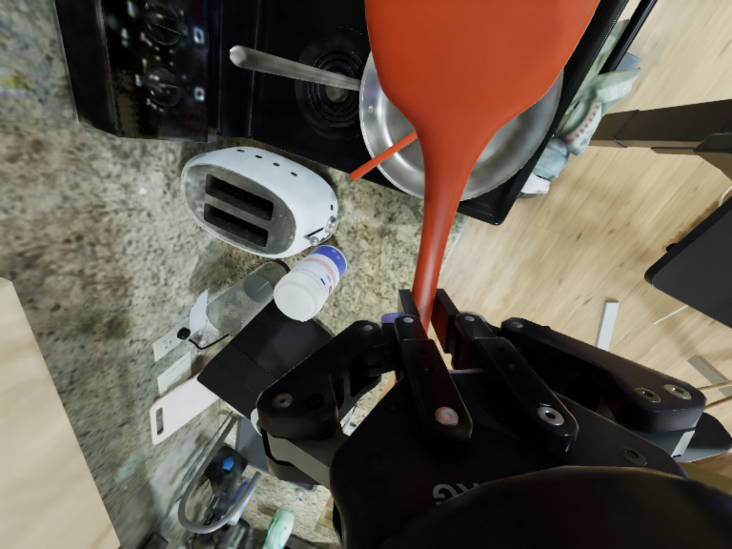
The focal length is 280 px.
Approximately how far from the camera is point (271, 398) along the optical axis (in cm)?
8.2

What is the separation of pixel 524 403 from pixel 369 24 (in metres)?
0.119

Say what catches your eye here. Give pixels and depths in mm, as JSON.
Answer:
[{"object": "white toaster", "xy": [235, 193], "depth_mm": 576}, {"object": "wipes canister", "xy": [304, 287], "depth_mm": 566}, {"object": "range knob", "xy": [164, 28], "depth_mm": 351}, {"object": "transparent water tank", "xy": [257, 286], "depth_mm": 680}]

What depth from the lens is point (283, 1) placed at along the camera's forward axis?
1.615 feet

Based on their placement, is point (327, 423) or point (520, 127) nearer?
point (327, 423)

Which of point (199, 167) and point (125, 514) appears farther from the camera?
point (125, 514)

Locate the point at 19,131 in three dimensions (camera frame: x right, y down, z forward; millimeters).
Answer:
(-411, -170, 331)

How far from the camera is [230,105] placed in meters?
0.522

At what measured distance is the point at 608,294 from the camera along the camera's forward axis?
1449 millimetres

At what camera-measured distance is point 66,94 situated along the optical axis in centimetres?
35.9

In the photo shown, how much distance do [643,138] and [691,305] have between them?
50.5 centimetres

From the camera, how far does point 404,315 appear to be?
0.419 feet

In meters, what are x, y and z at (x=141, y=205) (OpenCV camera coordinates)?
(-0.414, -0.128, 0.515)

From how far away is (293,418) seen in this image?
7.6 cm

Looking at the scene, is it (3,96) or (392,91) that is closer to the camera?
(392,91)

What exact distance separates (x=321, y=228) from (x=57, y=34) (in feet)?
1.404

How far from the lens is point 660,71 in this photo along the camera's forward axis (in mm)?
1055

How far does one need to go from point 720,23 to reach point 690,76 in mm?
154
